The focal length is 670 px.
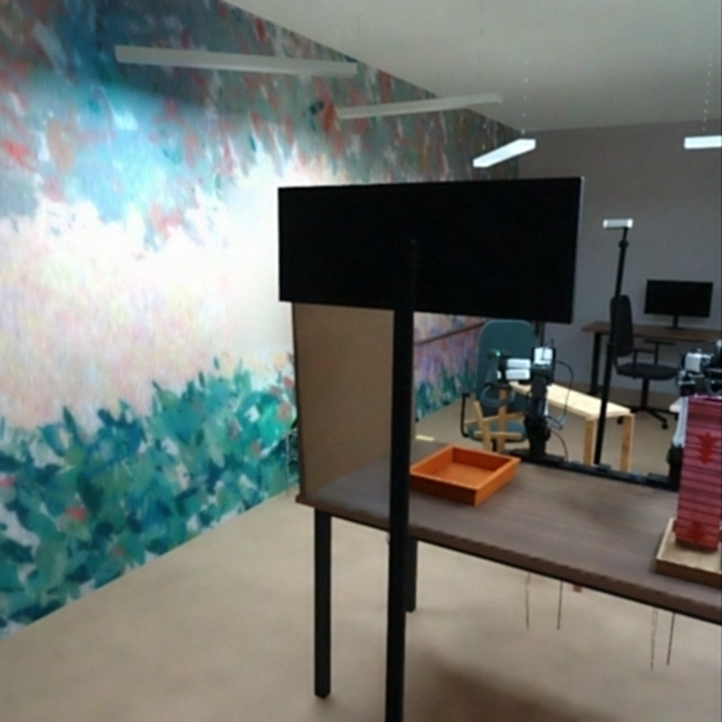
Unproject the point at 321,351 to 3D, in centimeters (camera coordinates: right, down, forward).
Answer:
(-13.5, -3.3, 226.8)

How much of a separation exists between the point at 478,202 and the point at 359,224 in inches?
13.79

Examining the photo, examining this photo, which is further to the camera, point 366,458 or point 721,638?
point 721,638

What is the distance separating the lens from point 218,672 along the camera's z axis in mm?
2521

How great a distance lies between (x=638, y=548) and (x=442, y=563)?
1.610 metres

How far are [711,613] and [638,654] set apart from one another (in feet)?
4.061

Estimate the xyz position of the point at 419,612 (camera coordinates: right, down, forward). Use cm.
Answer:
(25.8, 110.5, 293.9)

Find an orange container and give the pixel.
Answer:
(468,482)

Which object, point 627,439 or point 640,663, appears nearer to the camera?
point 640,663

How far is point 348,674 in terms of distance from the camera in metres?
2.519

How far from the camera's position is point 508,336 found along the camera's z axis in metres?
3.730

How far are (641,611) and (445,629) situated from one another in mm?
904

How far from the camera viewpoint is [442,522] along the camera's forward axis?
6.730ft

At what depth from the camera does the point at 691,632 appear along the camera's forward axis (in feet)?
9.241

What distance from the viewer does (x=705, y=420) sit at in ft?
5.875

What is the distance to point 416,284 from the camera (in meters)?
1.781

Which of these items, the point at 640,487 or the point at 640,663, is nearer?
the point at 640,487

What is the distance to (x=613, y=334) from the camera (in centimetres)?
238.3
